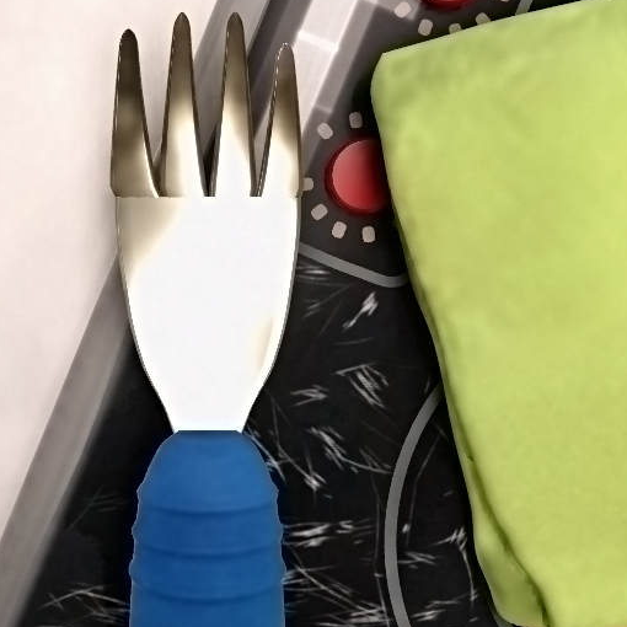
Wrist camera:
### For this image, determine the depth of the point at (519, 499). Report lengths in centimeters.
10.7 centimeters.

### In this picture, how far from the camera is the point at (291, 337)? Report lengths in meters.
0.105 meters.

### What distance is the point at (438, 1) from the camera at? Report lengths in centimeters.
9.8 centimeters.

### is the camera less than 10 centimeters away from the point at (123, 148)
Yep.

